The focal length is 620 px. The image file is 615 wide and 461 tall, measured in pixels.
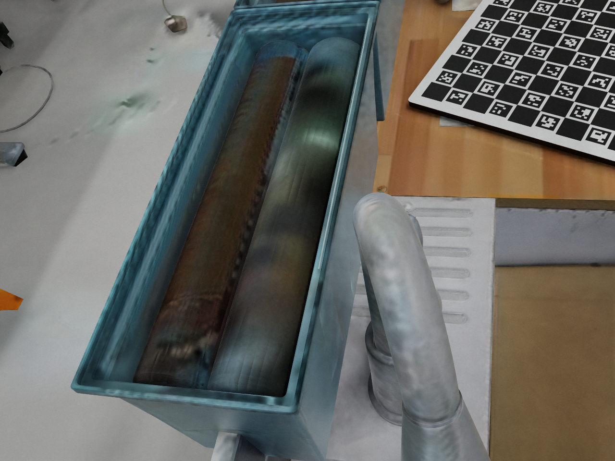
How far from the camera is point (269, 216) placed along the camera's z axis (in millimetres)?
313

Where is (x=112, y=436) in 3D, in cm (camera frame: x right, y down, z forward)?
(-33.8, 35.7, 107.1)

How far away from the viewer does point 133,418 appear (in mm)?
1083

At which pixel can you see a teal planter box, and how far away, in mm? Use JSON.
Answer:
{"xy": [281, 112], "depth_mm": 368}

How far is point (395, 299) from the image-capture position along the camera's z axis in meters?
0.199

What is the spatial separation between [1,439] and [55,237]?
456 mm

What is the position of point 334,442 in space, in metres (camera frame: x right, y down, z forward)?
(0.017, 0.135, 0.393)

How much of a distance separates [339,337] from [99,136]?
4.538ft

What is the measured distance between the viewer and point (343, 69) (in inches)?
14.80

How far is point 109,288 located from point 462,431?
115.8cm

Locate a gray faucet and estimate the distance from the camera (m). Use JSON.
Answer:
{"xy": [421, 324], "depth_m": 0.196}

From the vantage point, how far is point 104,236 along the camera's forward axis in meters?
1.363

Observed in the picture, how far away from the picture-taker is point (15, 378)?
3.905ft

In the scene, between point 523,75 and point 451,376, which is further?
point 523,75

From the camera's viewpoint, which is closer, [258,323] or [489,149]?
[258,323]

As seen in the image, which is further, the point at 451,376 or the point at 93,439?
the point at 93,439

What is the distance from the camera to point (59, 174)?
1527mm

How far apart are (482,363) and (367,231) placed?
0.227m

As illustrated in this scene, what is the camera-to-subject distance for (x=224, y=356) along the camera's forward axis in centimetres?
27.1
